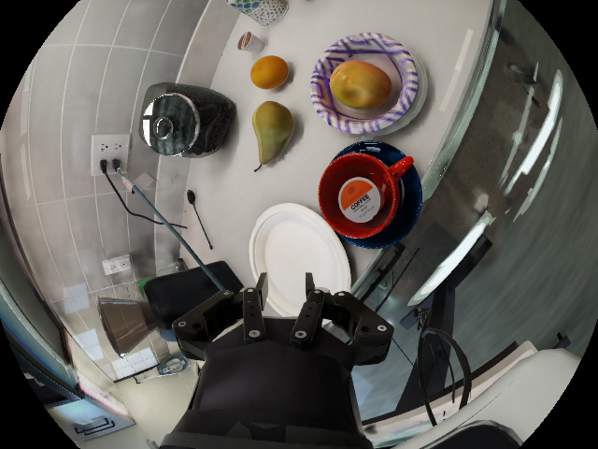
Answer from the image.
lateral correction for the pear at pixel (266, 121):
Left
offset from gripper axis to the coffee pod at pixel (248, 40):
Left: 9.1 centimetres / up: 39.6 centimetres
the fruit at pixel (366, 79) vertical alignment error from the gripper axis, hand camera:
Up: 21.1 centimetres
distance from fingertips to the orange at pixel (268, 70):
32.4 centimetres
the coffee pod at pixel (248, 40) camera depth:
31.5 centimetres
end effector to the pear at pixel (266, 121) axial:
12.3 centimetres
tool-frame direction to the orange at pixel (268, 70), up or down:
Up
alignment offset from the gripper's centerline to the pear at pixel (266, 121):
Left: 3.6 centimetres / up: 18.8 centimetres
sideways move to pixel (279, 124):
Left: 1.7 centimetres
